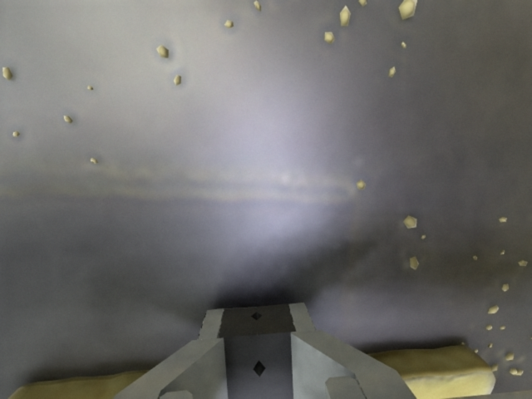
range to the point at x=519, y=390 from gripper tips (cm) = 11
